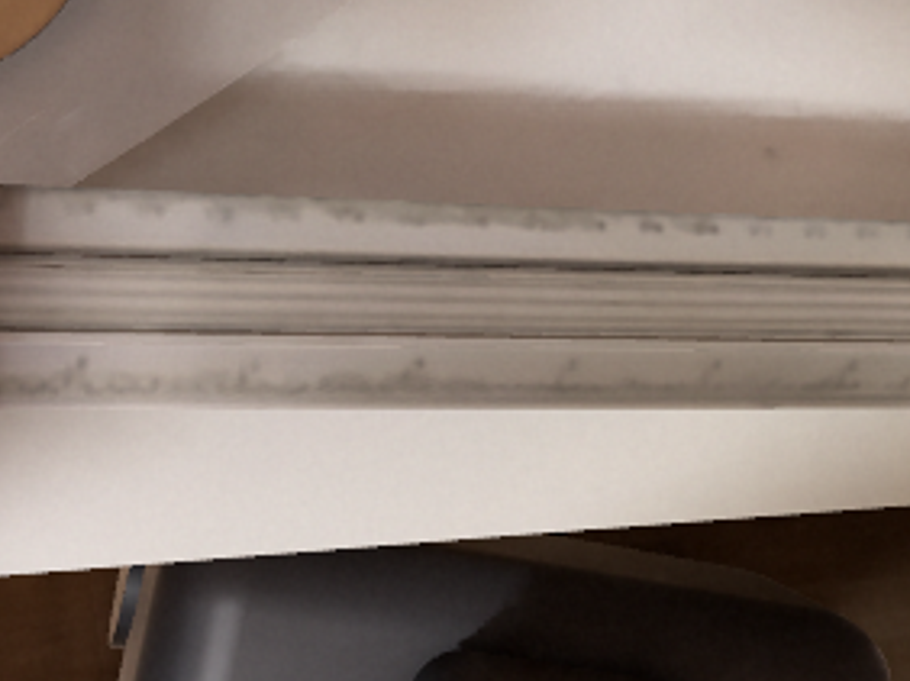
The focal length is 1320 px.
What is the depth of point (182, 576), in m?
0.742
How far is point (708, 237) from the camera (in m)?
0.213
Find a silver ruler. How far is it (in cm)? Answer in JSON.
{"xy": [330, 279], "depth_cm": 19.6}
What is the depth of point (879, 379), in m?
0.221
